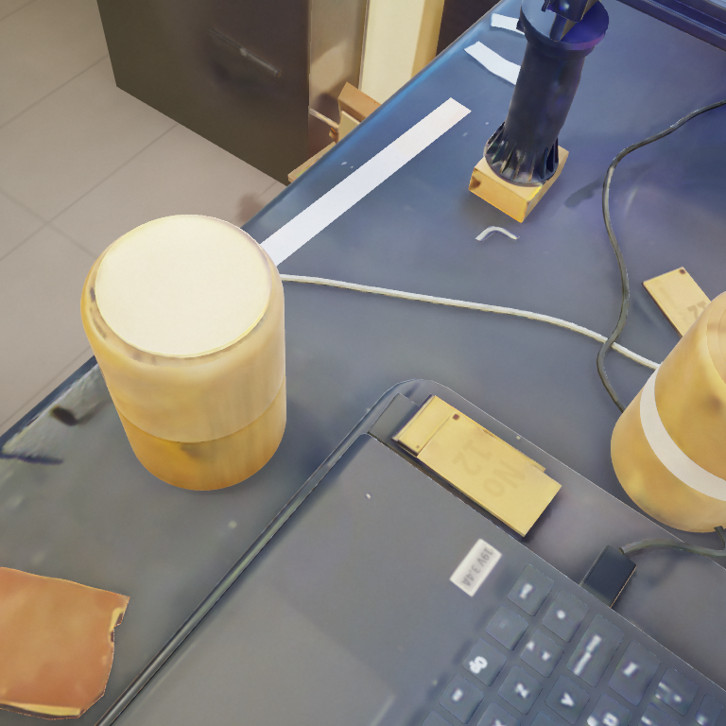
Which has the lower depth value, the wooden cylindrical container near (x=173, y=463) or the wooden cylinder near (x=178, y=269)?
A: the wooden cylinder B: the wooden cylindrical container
A
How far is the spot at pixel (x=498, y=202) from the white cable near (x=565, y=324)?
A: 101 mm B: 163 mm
A
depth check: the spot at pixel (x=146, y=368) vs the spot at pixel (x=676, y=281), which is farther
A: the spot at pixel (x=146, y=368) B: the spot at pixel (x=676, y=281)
B
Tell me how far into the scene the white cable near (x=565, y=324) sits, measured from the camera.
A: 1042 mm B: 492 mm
B
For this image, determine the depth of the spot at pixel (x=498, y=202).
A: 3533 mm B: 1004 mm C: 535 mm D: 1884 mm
C
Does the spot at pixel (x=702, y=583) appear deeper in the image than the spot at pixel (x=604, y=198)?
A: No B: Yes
A
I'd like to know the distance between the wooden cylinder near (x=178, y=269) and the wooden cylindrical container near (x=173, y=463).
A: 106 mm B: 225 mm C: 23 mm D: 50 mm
A
